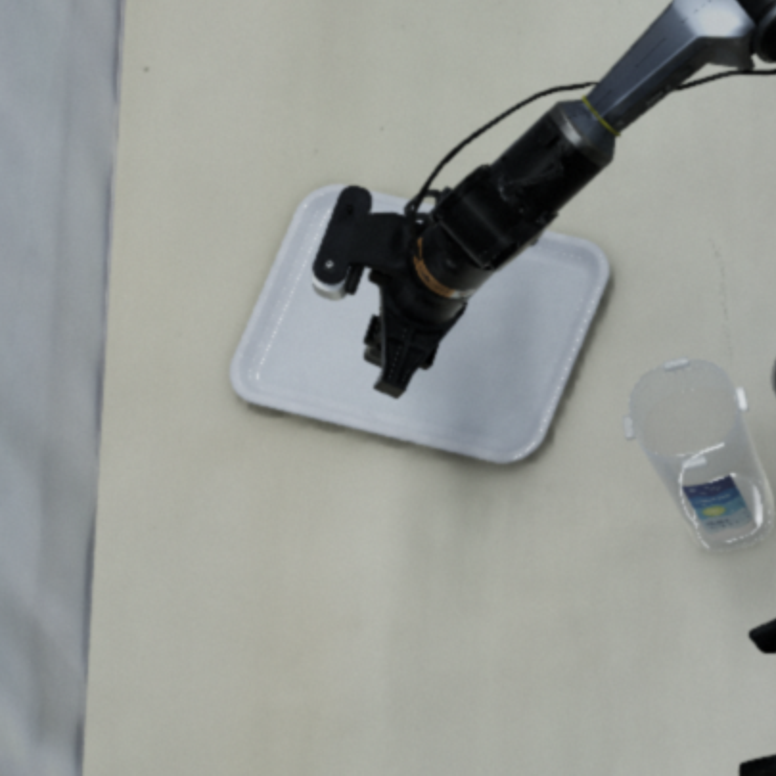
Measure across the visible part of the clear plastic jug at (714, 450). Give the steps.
True size ≈ 7.5 cm
Opposite edges: (652, 467), (752, 441)
Size in pixels = √((752 - 652)² + (467 - 441)²) = 103 px
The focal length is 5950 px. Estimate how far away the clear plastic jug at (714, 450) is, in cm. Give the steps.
Depth = focal length · true size / size in pixels = 5950 · 7.5 / 103 = 433.3 cm
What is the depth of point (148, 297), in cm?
459.9
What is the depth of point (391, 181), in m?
4.591
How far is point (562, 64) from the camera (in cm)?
460.2
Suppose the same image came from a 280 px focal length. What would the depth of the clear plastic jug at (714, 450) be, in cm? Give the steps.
Depth = focal length · true size / size in pixels = 280 · 7.5 / 103 = 20.4 cm
